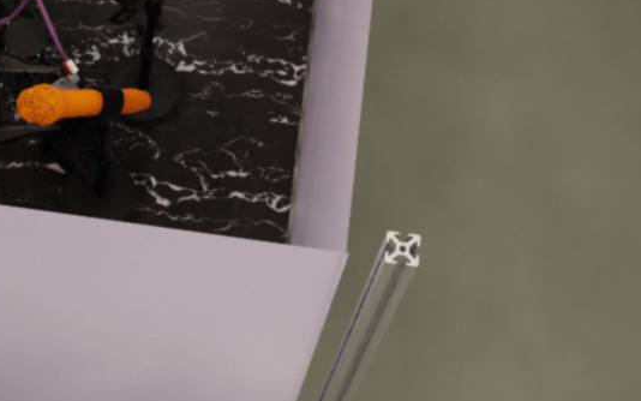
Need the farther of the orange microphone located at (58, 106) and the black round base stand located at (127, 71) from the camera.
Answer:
The black round base stand.
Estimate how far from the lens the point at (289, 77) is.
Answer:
Approximately 8.7 feet.
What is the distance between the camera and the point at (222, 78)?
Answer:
Approximately 8.6 feet.
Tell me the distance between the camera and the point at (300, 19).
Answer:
Approximately 8.8 feet.
